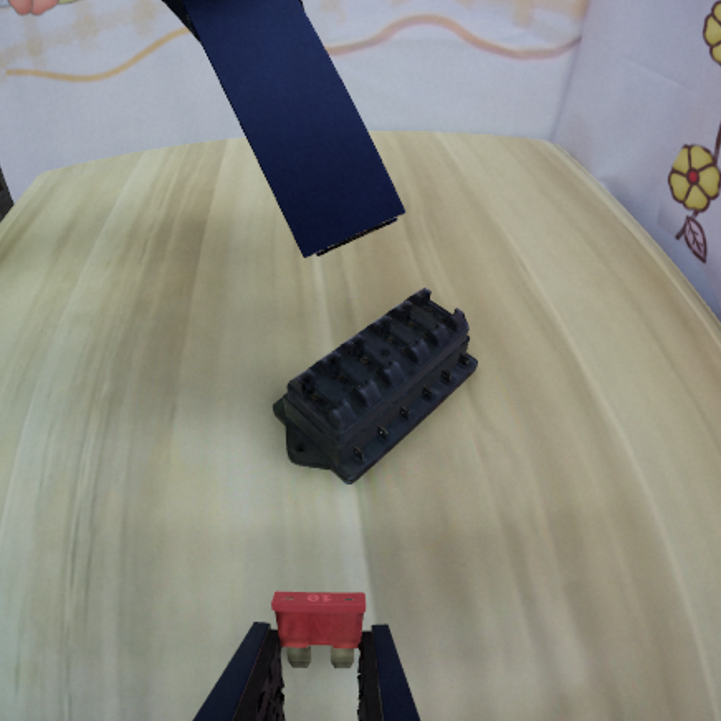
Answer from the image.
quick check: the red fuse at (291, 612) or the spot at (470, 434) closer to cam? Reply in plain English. It's the red fuse at (291, 612).
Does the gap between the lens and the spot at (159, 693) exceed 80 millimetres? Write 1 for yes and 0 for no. 1
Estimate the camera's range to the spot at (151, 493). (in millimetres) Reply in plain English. Roughly 179 millimetres.
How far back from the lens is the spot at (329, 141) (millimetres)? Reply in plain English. Maybe 98 millimetres.
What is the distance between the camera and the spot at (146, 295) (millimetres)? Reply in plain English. Estimated at 260 millimetres.
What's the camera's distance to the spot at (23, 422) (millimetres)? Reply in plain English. Estimated at 195 millimetres.
